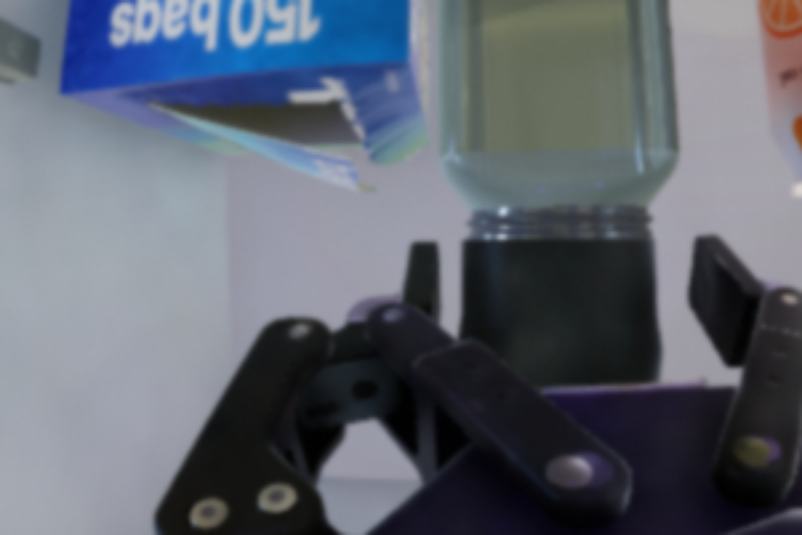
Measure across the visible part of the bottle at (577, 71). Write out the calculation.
Physical span ~ 5.4 cm
Endpoints: (437, 71), (673, 71)
Span in pixels = 673 - 437 = 236 px
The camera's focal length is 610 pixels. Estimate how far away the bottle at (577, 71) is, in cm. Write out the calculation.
Distance from the camera = focal length * physical span / span in pixels = 610 * 5.4 / 236 = 14.0 cm
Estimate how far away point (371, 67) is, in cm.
19.4
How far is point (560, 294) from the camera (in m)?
0.134
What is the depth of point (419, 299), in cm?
13.0
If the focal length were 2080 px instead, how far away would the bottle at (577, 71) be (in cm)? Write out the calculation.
Distance from the camera = focal length * physical span / span in pixels = 2080 * 5.4 / 236 = 47.6 cm
